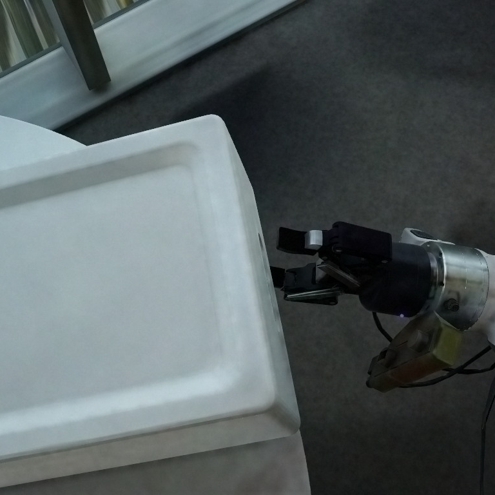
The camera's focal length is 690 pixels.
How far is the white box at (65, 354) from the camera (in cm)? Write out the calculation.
Real size: about 29.3 cm
Edge pixels: (30, 160), (87, 472)
Size in the image = sqrt((87 - 30)^2 + (472 - 160)^2) = 317 px
Distance from the camera = focal length * real size / size in the image = 690 * 29.3 / 317 = 63.8 cm
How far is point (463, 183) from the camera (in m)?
1.567
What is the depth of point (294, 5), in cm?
176.9
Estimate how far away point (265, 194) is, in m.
1.605
